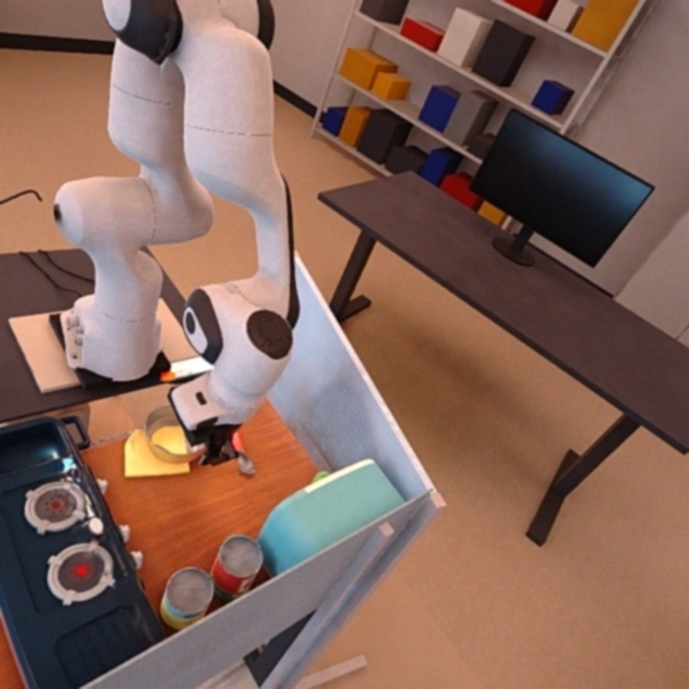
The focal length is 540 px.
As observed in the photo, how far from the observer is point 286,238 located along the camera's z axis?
78.9cm

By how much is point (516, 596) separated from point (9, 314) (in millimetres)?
1782

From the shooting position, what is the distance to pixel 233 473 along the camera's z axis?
1010mm

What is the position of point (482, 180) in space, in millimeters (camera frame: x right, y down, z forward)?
(565, -671, 2226)

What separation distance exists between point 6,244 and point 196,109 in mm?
2094

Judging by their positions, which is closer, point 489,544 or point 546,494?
point 489,544

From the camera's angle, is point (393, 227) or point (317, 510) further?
point (393, 227)

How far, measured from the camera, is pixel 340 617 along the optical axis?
1.13m

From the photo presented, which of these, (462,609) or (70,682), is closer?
(70,682)

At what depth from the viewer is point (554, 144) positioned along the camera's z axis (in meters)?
2.03

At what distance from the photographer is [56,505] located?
2.631 ft

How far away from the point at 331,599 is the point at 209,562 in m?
0.23

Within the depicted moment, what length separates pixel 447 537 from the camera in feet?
6.53

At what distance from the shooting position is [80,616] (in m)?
0.71

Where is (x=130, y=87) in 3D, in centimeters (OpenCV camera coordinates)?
(-29.1, -35.0, 74.2)

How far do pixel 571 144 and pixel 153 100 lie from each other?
1708 mm

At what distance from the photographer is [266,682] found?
3.918 feet

